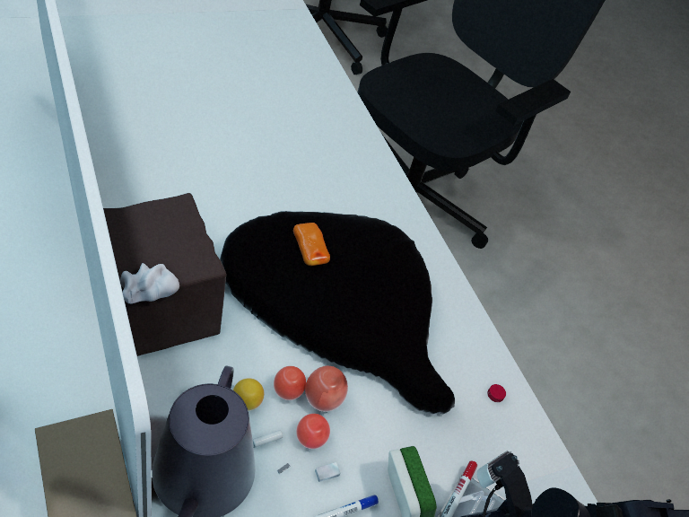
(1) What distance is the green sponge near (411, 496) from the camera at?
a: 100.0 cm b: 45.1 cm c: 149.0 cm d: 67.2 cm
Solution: a
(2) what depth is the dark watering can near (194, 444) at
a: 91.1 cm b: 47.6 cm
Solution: a
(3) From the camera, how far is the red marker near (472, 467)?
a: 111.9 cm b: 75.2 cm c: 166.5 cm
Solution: a
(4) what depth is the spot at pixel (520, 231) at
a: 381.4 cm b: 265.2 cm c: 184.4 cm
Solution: b
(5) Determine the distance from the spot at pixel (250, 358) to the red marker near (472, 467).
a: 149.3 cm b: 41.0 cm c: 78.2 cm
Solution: b
